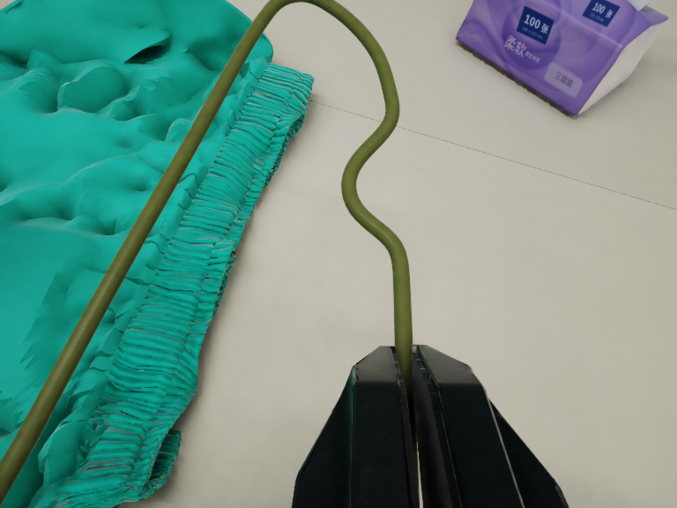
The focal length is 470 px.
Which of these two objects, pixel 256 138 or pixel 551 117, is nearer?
pixel 256 138

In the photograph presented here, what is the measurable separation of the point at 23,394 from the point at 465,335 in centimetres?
19.0

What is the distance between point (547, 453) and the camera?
205 mm

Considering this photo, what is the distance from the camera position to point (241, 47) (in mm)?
141

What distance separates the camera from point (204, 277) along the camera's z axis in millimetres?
220

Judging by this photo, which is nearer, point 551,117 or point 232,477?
point 232,477

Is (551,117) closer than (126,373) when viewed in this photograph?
No

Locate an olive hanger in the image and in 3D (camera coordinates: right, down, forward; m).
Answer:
(403, 323), at (0.015, 0.016, 0.106)

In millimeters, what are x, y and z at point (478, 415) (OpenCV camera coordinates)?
(20, 23, 67)

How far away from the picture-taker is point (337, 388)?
209mm

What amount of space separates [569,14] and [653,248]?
0.174m

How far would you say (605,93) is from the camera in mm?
373

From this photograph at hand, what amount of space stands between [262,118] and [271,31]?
0.130 m

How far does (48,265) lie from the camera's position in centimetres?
19.1

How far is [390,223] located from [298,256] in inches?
2.33

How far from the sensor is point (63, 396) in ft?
0.574

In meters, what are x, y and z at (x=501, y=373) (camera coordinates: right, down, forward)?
(0.078, 0.057, 0.224)

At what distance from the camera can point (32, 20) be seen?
0.279 metres
